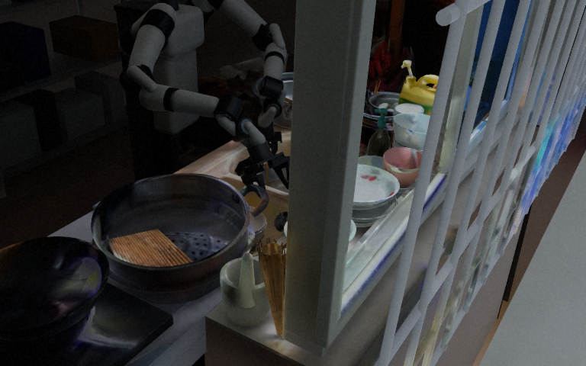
Question: Is it the case that the stone pestle at (246, 289) lies farther from the camera than the surface at (13, 154)?
A. No
B. Yes
Answer: A. No

Question: distance camera the black pot at (62, 276)
A. 130 centimetres
B. 232 centimetres
Answer: A. 130 centimetres

Question: Camera distance of the surface at (61, 264)?
A. 629 centimetres
B. 131 centimetres
C. 1375 centimetres
D. 288 centimetres
Answer: B. 131 centimetres

